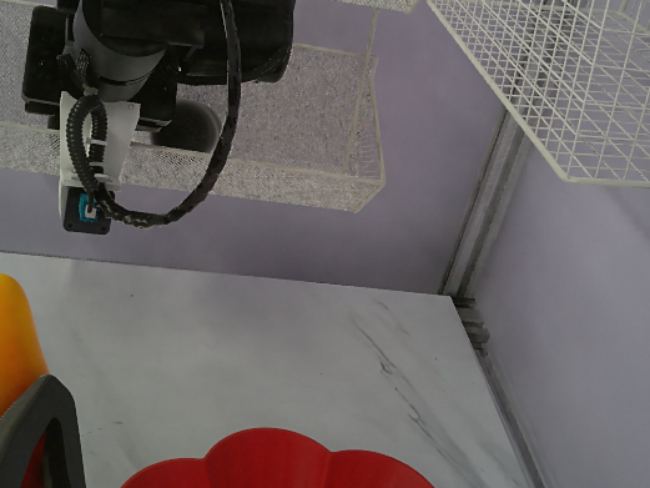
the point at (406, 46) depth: 74.5cm
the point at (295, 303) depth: 77.8cm
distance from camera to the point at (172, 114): 57.7cm
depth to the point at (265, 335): 73.0cm
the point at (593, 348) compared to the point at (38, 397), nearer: the point at (38, 397)
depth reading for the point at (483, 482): 63.9cm
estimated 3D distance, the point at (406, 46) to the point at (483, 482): 37.0cm
